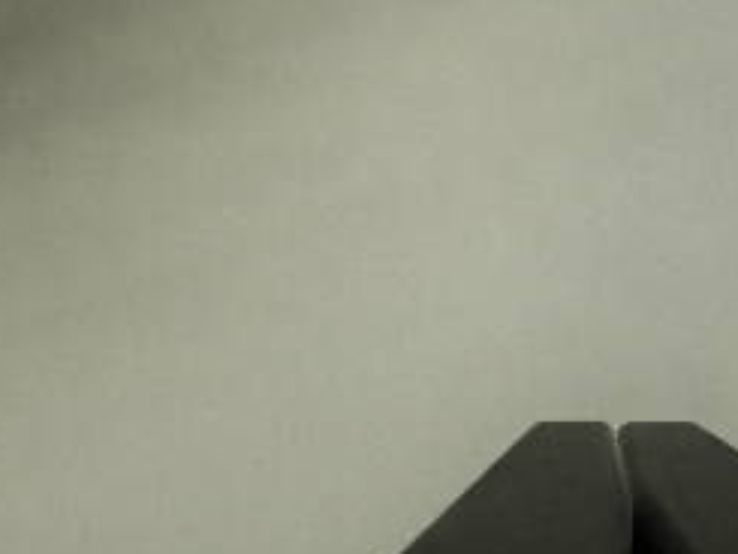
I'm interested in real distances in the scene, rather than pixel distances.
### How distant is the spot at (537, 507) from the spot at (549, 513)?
It comes to 0.1cm.

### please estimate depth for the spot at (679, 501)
About 9.7cm.

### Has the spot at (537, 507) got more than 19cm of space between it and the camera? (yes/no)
No.

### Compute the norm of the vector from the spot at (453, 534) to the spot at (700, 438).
roughly 2.0cm

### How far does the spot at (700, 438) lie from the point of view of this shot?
Around 10.8cm.

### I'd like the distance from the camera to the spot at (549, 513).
About 9.6cm.

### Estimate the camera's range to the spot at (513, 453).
Roughly 10.5cm from the viewpoint.

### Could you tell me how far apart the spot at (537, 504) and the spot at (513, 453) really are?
Around 0.9cm, point to point.

